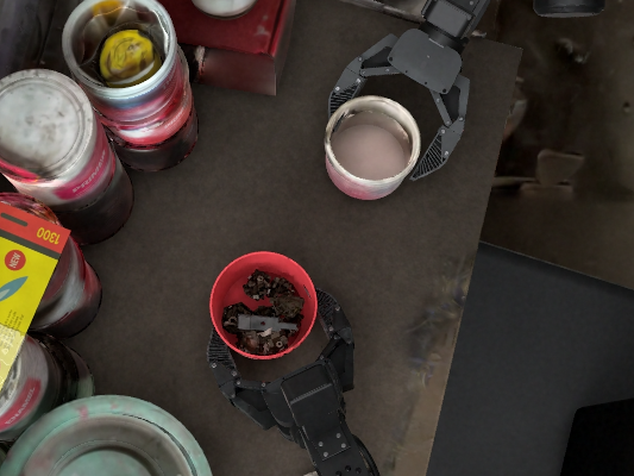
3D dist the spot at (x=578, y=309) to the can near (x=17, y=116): 37.2 in
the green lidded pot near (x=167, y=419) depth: 34.9 in
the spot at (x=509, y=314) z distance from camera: 56.2 in
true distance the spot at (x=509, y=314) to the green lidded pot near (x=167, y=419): 27.7 in
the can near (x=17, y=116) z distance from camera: 32.1 in
